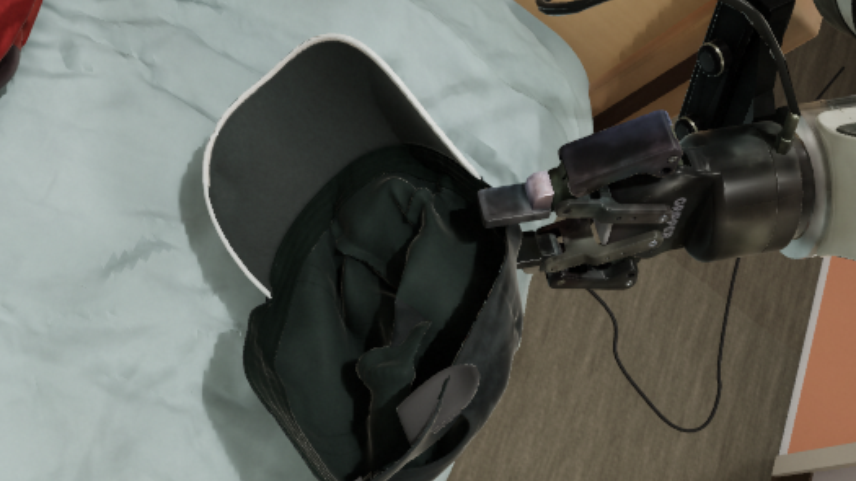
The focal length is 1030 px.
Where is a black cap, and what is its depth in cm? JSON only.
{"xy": [335, 253], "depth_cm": 64.0}
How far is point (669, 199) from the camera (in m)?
0.57
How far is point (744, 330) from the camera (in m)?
2.15
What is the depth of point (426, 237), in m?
0.58
